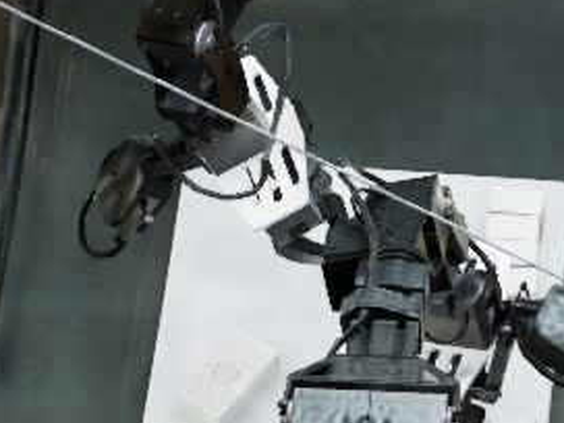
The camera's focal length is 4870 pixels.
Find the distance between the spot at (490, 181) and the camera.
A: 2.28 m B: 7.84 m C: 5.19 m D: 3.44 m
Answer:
D
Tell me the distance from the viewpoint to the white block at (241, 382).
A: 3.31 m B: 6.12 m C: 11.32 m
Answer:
A
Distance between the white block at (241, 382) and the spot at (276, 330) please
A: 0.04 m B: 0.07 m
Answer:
B
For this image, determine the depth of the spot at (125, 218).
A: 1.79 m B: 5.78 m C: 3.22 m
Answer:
C
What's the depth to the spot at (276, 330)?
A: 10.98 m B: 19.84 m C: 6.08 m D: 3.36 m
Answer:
D
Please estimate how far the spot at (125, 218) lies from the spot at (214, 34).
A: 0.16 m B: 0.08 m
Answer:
A
